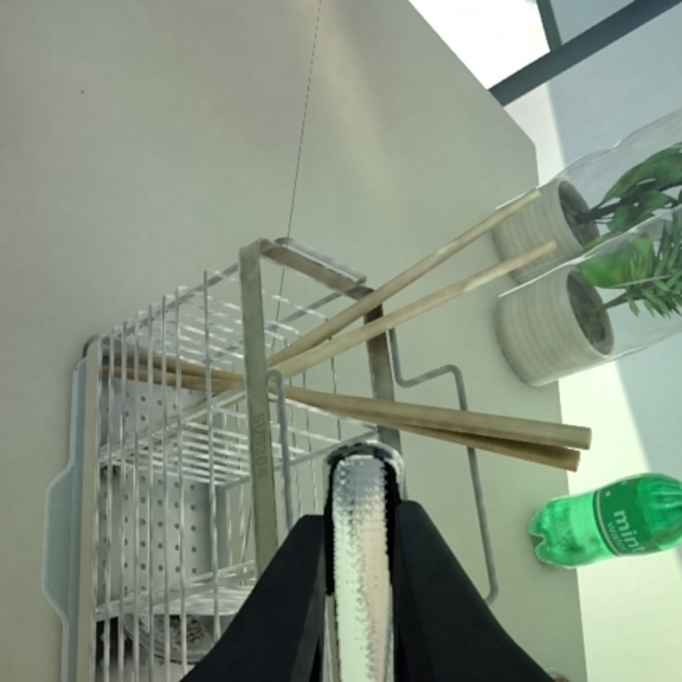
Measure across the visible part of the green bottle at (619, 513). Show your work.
Real size ≈ 6.0 cm
Opposite edges: (610, 483), (632, 556)
Size in pixels = √((632 - 610)² + (556 - 483)²) = 76 px
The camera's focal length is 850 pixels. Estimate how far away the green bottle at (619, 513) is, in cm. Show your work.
Distance = focal length · real size / size in pixels = 850 · 6.0 / 76 = 67.1 cm
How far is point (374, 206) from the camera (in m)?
0.74
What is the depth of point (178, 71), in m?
0.59
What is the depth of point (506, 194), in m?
0.98
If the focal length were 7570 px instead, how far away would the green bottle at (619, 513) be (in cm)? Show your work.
Distance = focal length · real size / size in pixels = 7570 · 6.0 / 76 = 597.6 cm
